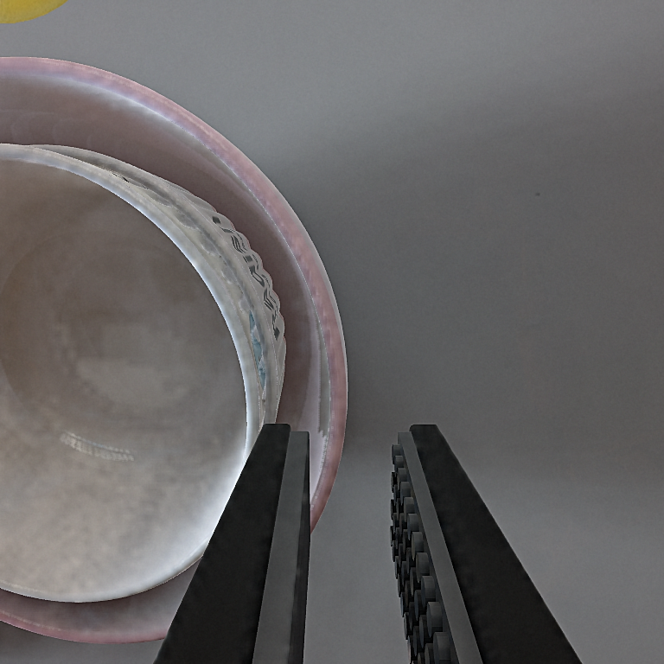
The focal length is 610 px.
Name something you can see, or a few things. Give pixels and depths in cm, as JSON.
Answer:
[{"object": "small white bowl", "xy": [273, 339], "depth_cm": 15.0}]

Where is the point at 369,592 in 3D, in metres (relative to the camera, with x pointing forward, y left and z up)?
(0.244, -0.015, -0.105)

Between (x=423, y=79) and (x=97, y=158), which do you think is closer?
(x=97, y=158)

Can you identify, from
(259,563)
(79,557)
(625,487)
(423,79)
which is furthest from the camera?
(625,487)

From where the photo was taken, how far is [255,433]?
0.444ft

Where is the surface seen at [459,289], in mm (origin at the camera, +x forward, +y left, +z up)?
(209, -44, 15)

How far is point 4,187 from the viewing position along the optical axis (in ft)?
0.52

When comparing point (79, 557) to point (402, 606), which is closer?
point (402, 606)

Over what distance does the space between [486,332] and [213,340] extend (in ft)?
0.30

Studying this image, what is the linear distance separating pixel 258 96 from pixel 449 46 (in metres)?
0.06

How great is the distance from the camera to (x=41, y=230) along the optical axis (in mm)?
184

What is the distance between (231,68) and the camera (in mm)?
204

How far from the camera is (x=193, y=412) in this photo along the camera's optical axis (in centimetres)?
19.9

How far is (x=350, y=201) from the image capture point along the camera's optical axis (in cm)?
20.8

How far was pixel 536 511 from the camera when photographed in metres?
0.22

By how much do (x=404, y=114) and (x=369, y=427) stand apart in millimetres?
111

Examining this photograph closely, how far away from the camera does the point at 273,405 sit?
15.0 cm

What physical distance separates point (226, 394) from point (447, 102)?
4.63 inches
